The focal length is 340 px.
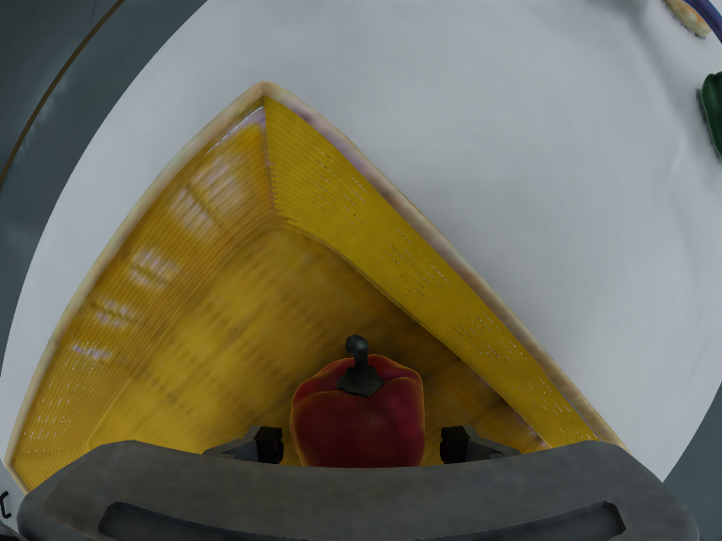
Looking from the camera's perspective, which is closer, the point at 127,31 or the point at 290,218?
the point at 290,218

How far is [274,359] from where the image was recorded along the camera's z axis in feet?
0.605

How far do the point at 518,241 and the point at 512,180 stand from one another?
0.128 feet

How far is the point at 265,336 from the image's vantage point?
0.184 meters

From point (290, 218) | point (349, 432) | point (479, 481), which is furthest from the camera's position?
point (290, 218)

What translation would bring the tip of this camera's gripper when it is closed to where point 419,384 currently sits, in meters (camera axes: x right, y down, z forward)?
(0.027, -0.031, -0.002)

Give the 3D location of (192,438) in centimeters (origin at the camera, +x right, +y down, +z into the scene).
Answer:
(-10.9, 10.8, 18.4)

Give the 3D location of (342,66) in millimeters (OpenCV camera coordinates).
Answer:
(-12, -134, 196)

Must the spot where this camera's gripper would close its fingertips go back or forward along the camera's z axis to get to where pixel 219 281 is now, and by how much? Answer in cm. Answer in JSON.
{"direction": "forward", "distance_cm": 3.1}

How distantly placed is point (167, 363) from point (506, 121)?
0.876ft

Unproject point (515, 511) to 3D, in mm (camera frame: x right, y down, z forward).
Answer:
(43, 67, 71)

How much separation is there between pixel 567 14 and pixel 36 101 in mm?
1919

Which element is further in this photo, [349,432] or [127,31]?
[127,31]

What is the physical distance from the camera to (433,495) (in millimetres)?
84

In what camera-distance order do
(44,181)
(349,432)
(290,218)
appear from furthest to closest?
1. (44,181)
2. (290,218)
3. (349,432)

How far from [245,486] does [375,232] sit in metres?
0.113

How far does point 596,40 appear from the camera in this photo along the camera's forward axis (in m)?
0.198

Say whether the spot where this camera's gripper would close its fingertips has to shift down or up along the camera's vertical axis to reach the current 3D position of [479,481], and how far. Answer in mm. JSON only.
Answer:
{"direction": "up", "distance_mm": 17}

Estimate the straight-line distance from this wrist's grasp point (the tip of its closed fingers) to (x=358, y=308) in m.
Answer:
0.071

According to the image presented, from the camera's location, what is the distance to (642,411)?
0.199 meters

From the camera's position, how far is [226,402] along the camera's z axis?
0.604 feet

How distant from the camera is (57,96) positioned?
0.929 meters

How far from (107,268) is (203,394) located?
9.6 centimetres

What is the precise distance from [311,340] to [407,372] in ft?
0.193

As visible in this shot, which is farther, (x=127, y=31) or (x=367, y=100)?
(x=127, y=31)

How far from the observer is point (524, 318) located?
0.648ft

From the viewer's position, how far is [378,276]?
0.585 ft
